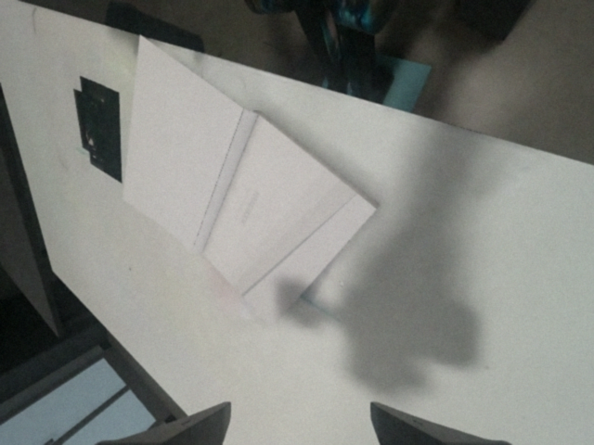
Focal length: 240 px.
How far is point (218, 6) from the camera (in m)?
1.039
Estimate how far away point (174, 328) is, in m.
0.497
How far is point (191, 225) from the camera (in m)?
0.318
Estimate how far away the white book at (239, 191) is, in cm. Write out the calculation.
Physical span ≈ 28.4 cm
Edges: (133, 99), (325, 266)
Span in the image = √((325 − 133)² + (266 − 99)²) = 254 px
Distance = focal length × physical span / span in the image = 240 × 28.4 / 254 = 26.8 cm
